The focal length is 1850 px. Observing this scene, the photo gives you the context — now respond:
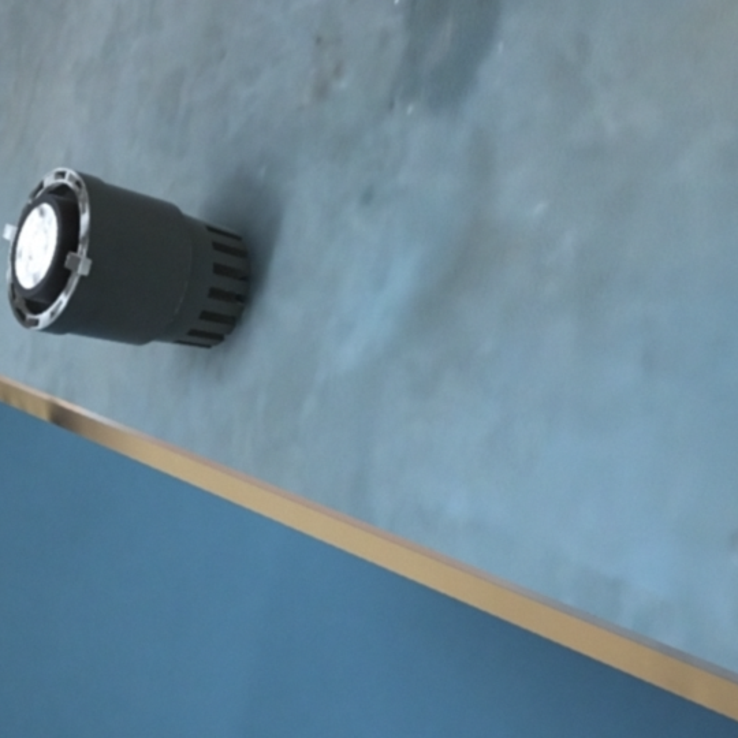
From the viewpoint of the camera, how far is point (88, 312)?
2.272 feet

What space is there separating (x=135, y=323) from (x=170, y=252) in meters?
0.03

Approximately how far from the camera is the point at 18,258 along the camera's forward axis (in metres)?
0.71

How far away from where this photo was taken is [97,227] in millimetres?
684

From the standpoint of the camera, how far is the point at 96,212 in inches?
27.01

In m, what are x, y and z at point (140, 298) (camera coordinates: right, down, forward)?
(-0.087, -0.027, 0.701)

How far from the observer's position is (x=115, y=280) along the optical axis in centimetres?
69.2

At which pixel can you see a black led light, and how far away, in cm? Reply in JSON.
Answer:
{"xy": [75, 280], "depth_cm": 68.1}

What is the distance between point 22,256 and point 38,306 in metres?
0.03

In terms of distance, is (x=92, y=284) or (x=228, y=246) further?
(x=228, y=246)

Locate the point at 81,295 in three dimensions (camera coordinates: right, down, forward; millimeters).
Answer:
(-107, -27, 686)

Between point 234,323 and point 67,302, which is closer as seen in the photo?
point 67,302

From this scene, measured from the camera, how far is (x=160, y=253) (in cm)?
70.2

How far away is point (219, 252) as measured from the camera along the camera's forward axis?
725mm

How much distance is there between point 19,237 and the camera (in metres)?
0.72

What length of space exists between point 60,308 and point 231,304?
74 mm

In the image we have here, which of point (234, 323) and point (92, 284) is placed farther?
point (234, 323)

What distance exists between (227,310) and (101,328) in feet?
0.17
